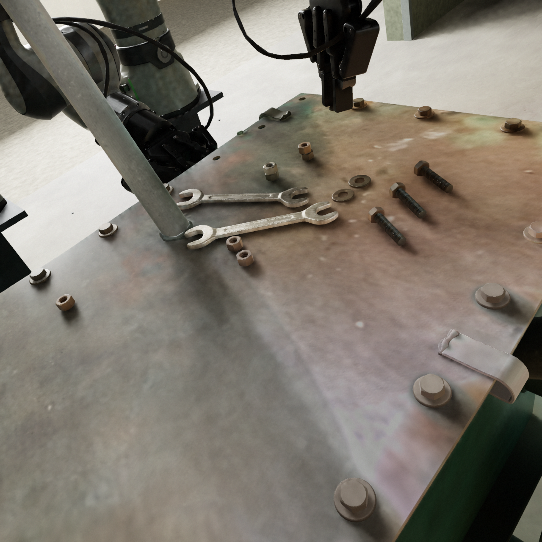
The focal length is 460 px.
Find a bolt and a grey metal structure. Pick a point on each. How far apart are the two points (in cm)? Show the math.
Bolt: pixel (423, 164), depth ≈ 46.4 cm
Grey metal structure: pixel (106, 134), depth ≈ 45.5 cm
Difference across the image ≈ 31.9 cm
Depth difference = 46.4 − 45.5 = 0.9 cm
Total distance = √(difference across the image² + depth difference²) = √(31.9² + 0.9²) = 31.9 cm
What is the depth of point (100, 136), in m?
0.456
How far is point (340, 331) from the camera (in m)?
0.350
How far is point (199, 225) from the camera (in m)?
0.492
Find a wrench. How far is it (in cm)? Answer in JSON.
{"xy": [192, 203], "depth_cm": 53.1}
